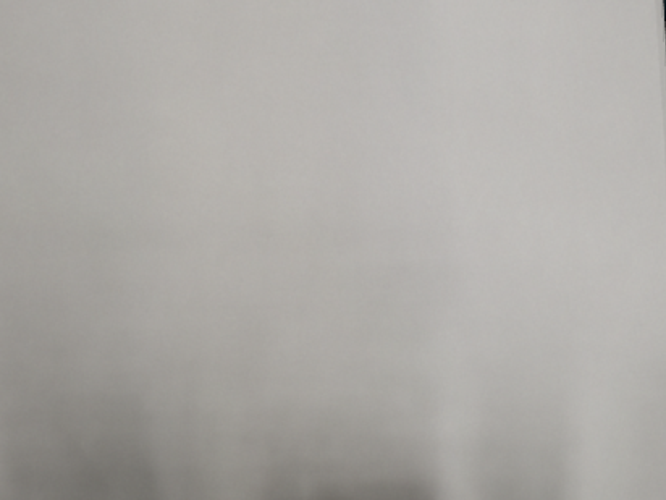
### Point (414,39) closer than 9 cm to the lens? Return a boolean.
false

